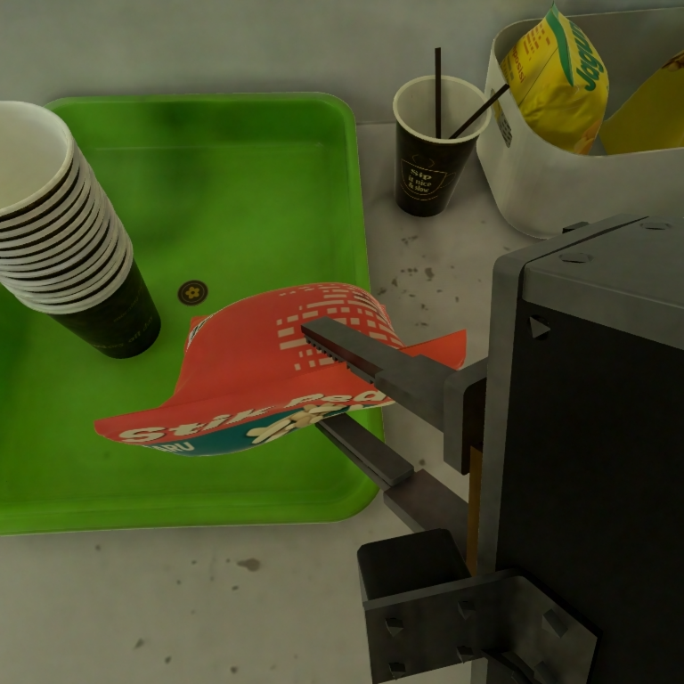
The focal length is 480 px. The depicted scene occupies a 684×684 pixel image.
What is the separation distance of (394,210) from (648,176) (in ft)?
0.643

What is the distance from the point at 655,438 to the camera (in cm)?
7.0

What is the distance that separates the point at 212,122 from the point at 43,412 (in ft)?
0.945

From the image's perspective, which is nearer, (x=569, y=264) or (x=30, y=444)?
(x=569, y=264)

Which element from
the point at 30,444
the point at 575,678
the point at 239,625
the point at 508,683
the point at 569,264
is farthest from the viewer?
the point at 30,444

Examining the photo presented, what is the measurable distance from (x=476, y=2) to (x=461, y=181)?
0.460 ft

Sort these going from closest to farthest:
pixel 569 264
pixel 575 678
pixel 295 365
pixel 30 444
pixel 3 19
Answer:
pixel 569 264
pixel 575 678
pixel 295 365
pixel 30 444
pixel 3 19

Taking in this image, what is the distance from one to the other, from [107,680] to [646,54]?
640 millimetres

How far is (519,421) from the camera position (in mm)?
91

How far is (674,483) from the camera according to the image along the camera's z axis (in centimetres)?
6.9

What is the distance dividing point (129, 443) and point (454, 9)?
1.375 ft

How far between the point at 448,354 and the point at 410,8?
345mm

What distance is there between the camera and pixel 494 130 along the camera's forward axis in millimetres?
402

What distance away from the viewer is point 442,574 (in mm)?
109

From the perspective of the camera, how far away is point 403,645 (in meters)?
0.106

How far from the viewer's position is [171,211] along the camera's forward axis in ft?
1.388

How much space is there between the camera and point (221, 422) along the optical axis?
18.3cm

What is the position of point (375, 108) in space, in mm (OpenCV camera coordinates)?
(33, -231, 475)

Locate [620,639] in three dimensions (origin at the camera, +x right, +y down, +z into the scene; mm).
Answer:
(51, 55, 88)

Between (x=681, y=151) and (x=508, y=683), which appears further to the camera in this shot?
(x=681, y=151)

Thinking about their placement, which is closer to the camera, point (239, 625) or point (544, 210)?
point (239, 625)

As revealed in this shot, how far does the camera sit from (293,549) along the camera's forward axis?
0.308 m

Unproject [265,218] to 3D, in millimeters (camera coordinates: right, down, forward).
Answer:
(-67, -108, 421)
